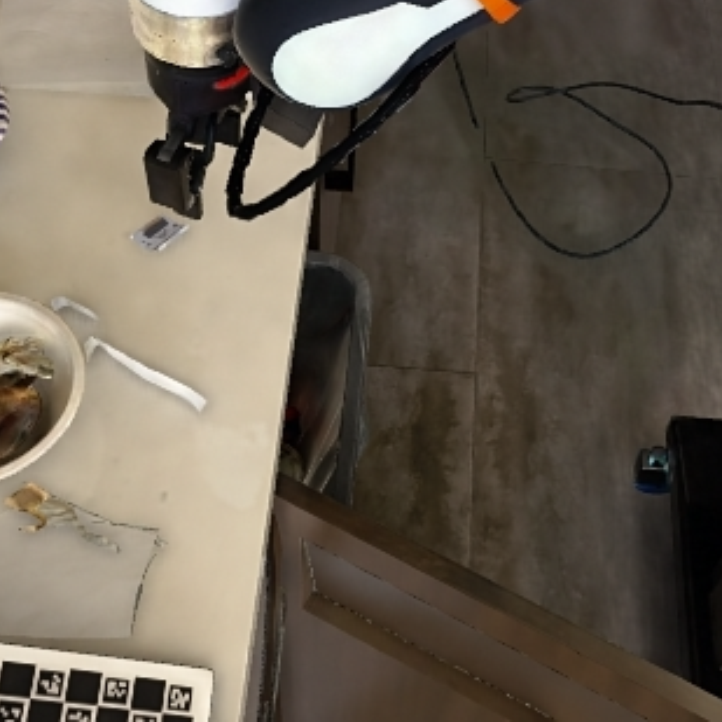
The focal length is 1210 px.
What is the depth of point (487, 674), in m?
1.016
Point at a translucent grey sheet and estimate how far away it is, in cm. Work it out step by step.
Position in the image: (54, 564)
Opposite edges: (18, 635), (39, 488)
Size in pixels = sqrt((39 - 18)^2 + (635 - 488)^2) = 148 px
Real size: about 10.0 cm
Depth = focal length * real size / size in pixels = 1210 * 10.0 / 148 = 81.8 cm
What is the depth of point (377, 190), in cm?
216.2
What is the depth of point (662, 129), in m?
2.331
